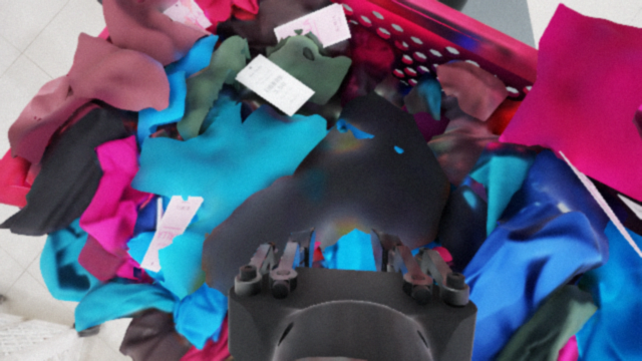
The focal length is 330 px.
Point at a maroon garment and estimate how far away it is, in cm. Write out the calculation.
Pixel: (124, 81)
Opposite edges: (113, 106), (129, 50)
Size in the image = sqrt((129 - 113)^2 + (106 - 50)^2) = 58 px
Physical size ≈ 6.3 cm
Depth = focal length * physical size / size in the image = 330 * 6.3 / 58 = 35.8 cm
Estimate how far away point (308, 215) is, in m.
0.33
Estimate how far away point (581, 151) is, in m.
0.25
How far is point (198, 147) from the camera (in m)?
0.36
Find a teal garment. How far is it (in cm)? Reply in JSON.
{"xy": [232, 167], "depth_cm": 33.6}
